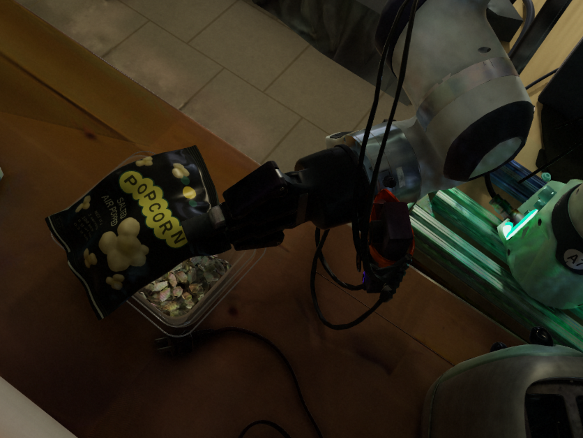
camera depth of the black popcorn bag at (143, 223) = 58 cm.
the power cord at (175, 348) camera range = 67 cm.
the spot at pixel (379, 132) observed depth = 61 cm.
